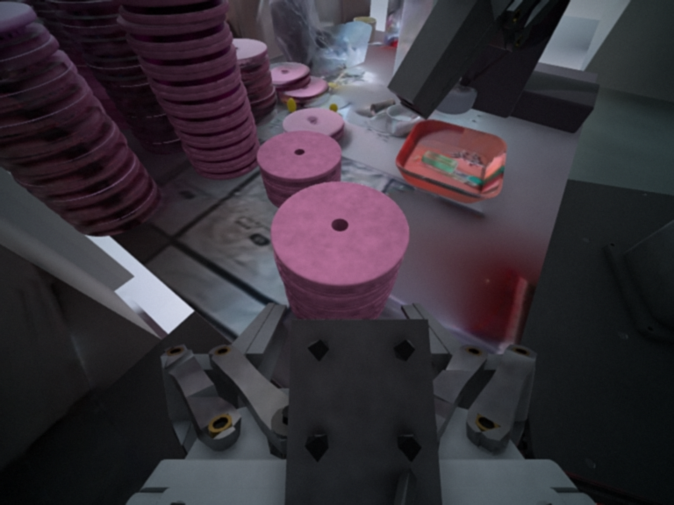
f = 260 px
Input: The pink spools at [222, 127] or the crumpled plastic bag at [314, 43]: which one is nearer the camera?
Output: I'd say the pink spools.
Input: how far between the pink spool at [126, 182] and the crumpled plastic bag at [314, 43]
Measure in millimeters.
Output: That's roughly 432mm.
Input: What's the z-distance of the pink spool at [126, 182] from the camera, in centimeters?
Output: Around 24.4cm.
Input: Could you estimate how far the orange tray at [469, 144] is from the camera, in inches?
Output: Roughly 13.7in.
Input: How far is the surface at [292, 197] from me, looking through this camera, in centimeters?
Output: The depth is 17.9cm.
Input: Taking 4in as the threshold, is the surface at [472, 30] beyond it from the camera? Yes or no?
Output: yes
